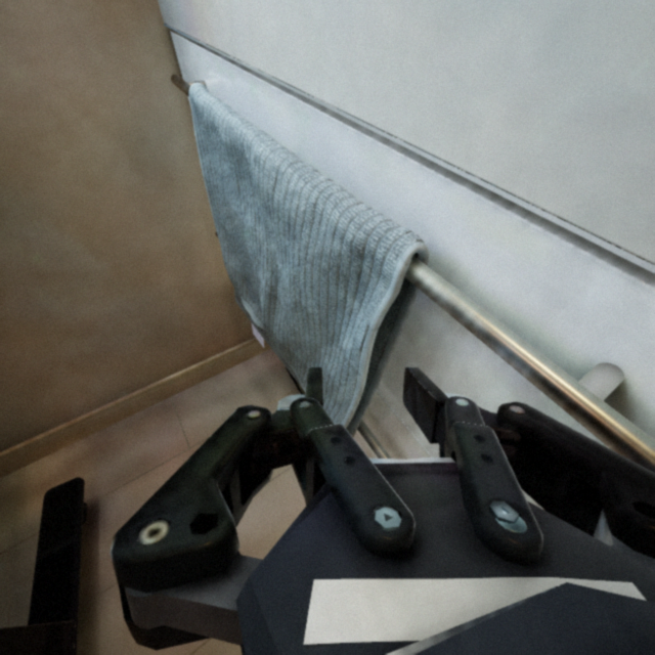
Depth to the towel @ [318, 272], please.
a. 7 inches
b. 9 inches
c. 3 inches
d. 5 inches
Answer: b
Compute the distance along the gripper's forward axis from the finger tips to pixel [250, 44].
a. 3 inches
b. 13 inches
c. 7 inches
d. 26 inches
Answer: c
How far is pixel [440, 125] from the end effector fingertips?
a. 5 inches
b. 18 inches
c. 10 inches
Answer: a
